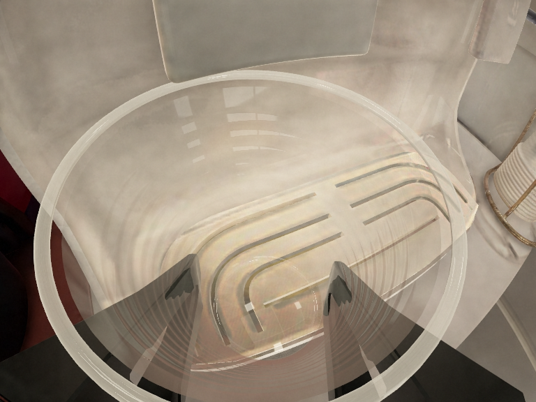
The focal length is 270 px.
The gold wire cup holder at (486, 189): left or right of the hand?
Pretty sure it's right.
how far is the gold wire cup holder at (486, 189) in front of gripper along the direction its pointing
The gold wire cup holder at (486, 189): 11 cm.
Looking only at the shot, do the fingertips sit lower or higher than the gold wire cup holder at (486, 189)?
In the shot, the fingertips appear lower than the gold wire cup holder at (486, 189).
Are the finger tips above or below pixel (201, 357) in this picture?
In the picture, the finger tips are above pixel (201, 357).
